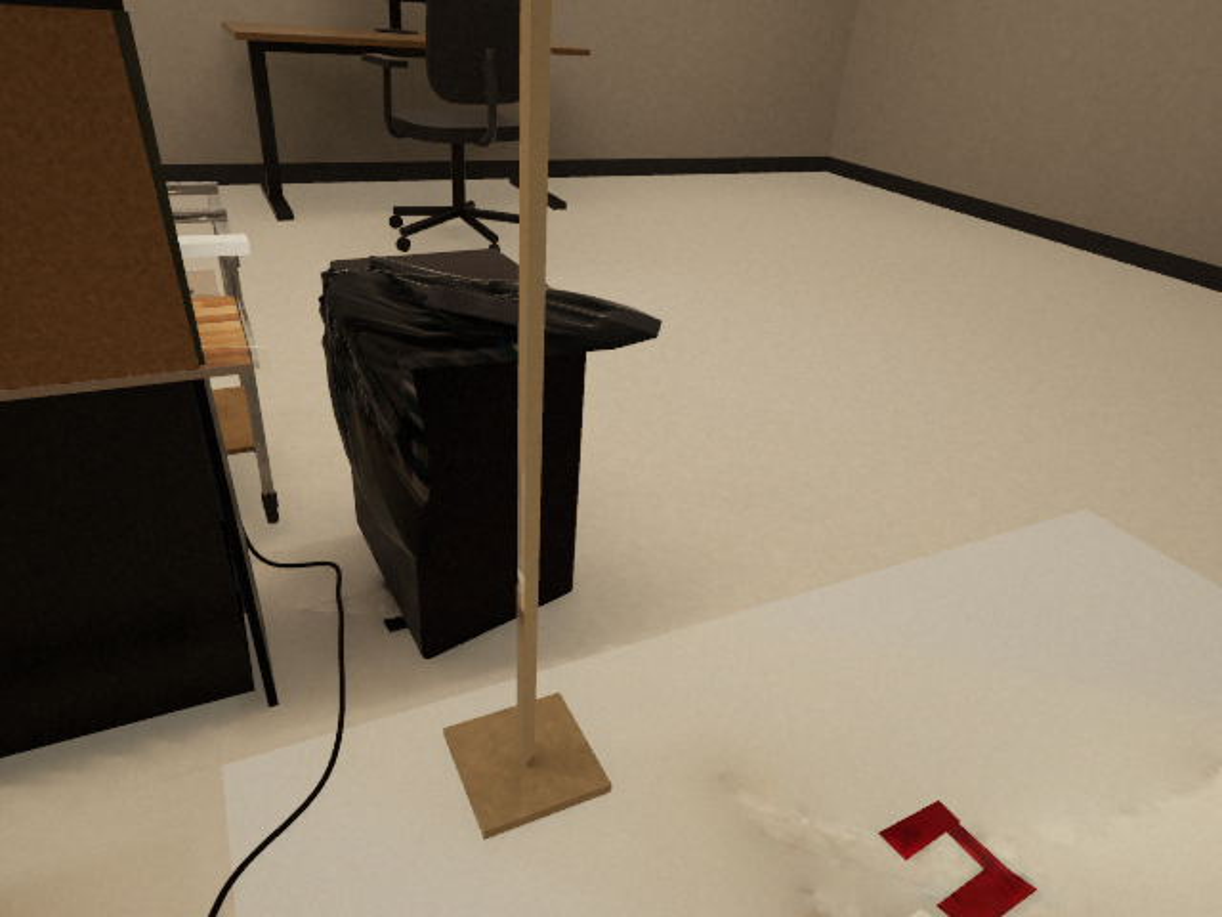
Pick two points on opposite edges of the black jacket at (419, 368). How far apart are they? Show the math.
Real size ~ 39.4 cm
Opposite edges: (419, 267), (419, 545)
Size in pixels = 545 - 267 = 278 px
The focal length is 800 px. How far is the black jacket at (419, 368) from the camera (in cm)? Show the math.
Depth = focal length * real size / size in pixels = 800 * 39.4 / 278 = 113.4 cm
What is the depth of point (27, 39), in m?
0.712
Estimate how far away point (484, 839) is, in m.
1.013
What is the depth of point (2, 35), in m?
0.703
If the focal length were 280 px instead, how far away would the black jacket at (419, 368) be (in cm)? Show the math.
Depth = focal length * real size / size in pixels = 280 * 39.4 / 278 = 39.7 cm
